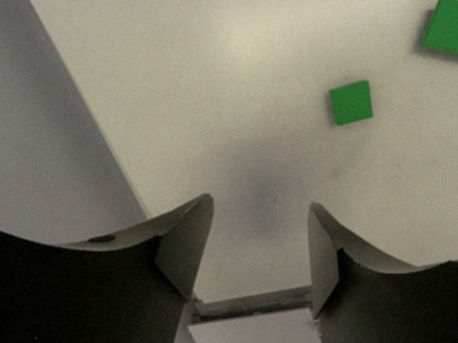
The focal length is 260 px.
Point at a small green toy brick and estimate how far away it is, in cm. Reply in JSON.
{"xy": [355, 106], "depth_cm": 22.7}
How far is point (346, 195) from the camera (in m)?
0.287
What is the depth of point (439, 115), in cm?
24.7
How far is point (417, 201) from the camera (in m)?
0.284
